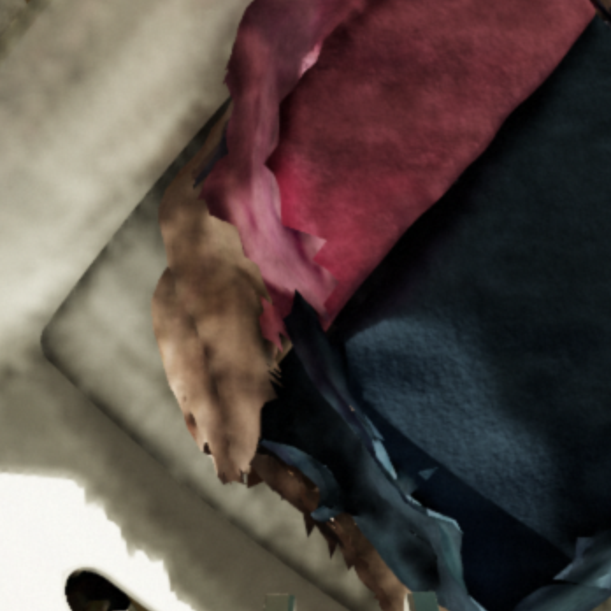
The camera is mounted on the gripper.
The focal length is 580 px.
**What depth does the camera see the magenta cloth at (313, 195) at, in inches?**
6.5 in

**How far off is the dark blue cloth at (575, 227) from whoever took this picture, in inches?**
6.4 in

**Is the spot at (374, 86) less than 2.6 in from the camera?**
No

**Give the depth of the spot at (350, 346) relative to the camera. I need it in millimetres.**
176 mm

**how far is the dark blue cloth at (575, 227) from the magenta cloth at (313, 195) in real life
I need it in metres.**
0.080 m

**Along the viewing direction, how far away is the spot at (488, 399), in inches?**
6.8 in

